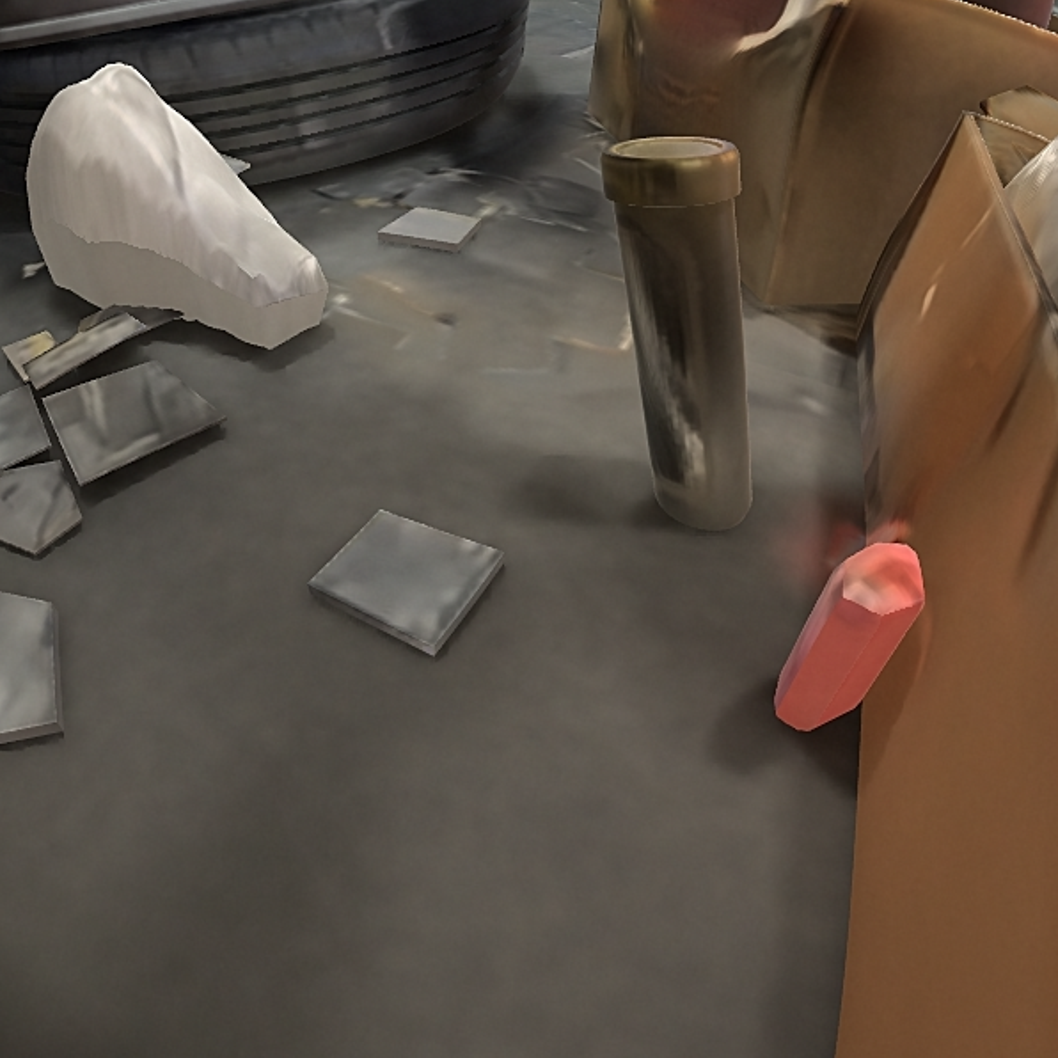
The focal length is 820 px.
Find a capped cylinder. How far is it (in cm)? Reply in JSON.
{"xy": [691, 286], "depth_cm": 28.4}
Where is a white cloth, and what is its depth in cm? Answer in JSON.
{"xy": [105, 201], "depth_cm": 34.2}
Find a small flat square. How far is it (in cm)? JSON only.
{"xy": [426, 226], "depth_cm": 48.3}
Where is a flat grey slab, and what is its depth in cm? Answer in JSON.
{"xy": [16, 703], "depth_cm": 24.8}
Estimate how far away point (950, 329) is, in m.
0.333
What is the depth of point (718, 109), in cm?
45.8
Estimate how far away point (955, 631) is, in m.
0.252
